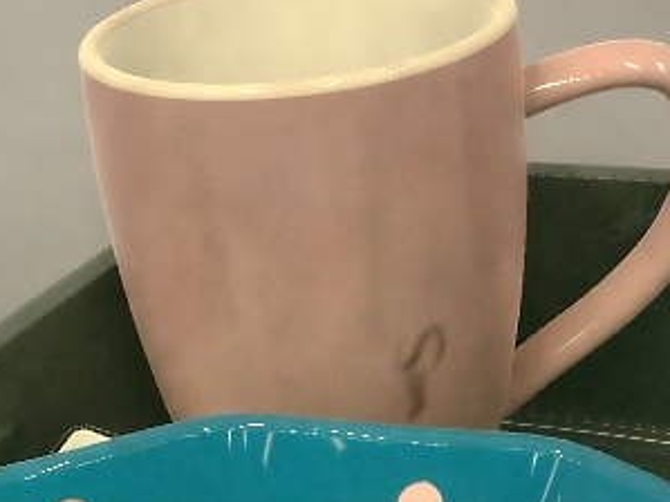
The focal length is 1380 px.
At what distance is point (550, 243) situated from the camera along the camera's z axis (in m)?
0.316

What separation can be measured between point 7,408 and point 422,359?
0.081m

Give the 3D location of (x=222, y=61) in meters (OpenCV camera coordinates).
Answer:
(-0.024, -0.041, 0.297)

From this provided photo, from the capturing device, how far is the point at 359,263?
0.776 ft

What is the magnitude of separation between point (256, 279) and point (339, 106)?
0.035 metres

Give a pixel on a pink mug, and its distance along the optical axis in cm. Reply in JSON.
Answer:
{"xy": [395, 247], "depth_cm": 23.7}

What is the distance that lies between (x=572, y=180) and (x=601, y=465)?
0.124 m

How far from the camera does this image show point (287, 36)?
299 millimetres

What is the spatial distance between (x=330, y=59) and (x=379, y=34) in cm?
1.3

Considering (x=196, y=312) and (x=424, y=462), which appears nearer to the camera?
(x=424, y=462)

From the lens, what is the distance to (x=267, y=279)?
238 millimetres

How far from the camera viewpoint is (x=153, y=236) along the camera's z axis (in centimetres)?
24.5

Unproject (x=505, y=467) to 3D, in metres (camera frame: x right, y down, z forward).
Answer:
(0.025, 0.031, 0.201)

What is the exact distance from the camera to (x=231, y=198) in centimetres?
23.2

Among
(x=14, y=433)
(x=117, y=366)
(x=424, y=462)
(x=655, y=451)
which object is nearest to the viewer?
(x=424, y=462)

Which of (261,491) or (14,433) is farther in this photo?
(14,433)

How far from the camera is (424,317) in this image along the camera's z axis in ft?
0.808

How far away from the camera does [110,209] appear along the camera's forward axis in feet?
0.840
